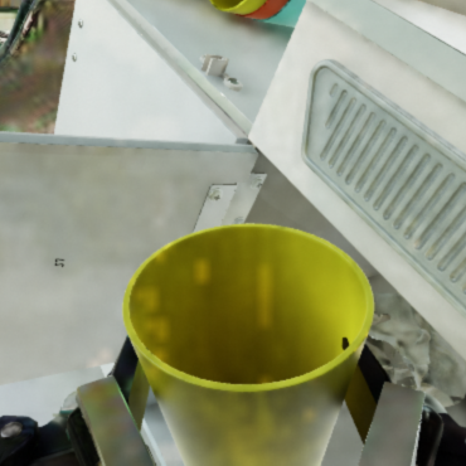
The forward distance from the fingertips along the gripper's pointing direction to the orange cup @ (261, 13) is 32cm.
Depth aside, aligning with the orange cup @ (261, 13) needs a move of 3cm to the right and 15cm up.
